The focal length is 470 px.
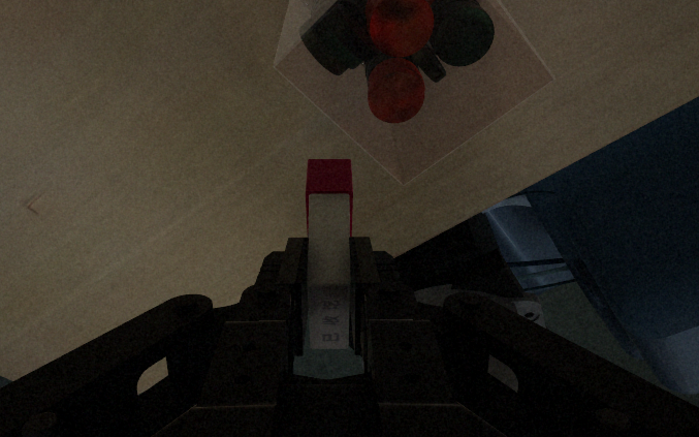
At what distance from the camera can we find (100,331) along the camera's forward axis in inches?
18.91

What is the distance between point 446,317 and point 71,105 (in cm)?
31.4

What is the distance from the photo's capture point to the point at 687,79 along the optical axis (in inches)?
12.50

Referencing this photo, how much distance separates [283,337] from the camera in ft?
0.289

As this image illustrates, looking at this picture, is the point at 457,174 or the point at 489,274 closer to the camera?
the point at 457,174

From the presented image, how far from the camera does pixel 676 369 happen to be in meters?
0.496

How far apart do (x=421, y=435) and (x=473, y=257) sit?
37.8cm

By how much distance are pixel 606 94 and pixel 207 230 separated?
0.319 metres

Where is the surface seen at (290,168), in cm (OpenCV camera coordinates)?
(-4.5, -3.8, 35.5)

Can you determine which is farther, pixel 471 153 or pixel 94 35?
pixel 471 153

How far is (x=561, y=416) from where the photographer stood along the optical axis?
88 mm

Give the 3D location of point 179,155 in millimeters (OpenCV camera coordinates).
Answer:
(-127, -47, 344)

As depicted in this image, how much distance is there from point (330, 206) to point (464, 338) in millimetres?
75

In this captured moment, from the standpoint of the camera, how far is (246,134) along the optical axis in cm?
33.5

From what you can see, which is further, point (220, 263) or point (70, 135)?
point (220, 263)

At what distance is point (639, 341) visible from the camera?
0.480 metres

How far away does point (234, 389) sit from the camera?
0.242ft
